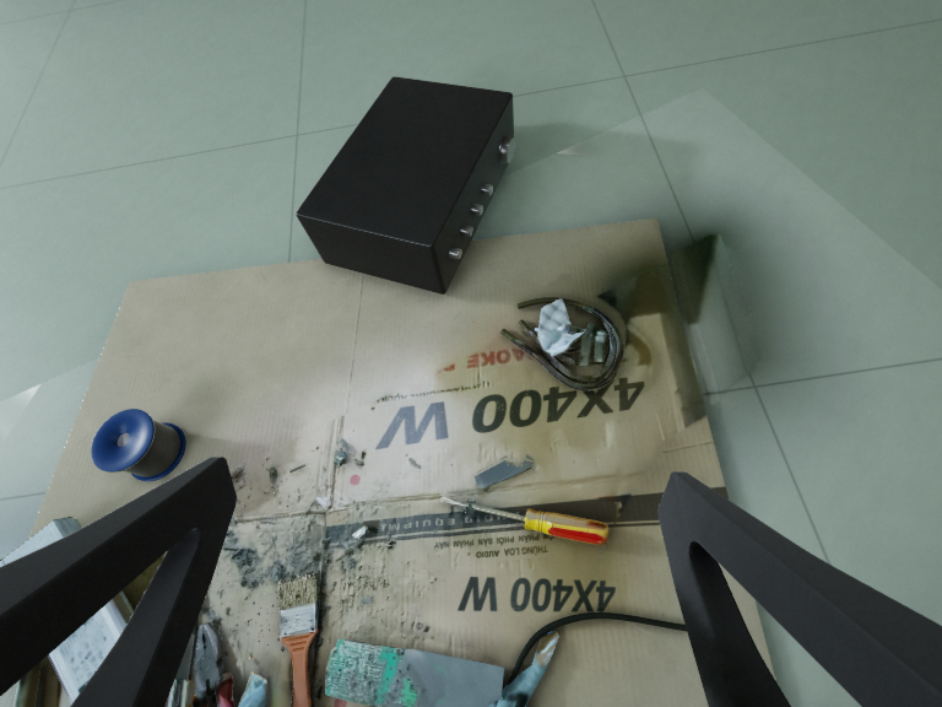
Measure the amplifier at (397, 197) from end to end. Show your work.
Physical size ≈ 31.4 cm
Edge pixels: (361, 272), (453, 84)
Size in pixels = √((453 − 361)² + (272 − 84)²) = 209 px
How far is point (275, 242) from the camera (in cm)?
75.5
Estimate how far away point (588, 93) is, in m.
0.83
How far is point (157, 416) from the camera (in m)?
0.63
